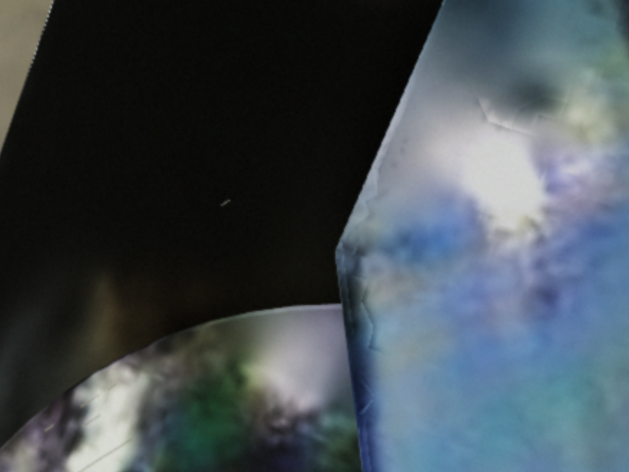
Estimate the distance from the camera to the spot at (528, 374). Answer: 17.2 cm.
What's the depth to the spot at (400, 423)? Answer: 17.5 cm.
Estimate the camera's range to the spot at (56, 449). Answer: 20.3 cm.
distance the spot at (541, 351) and the spot at (528, 374) Answer: 0.5 cm.
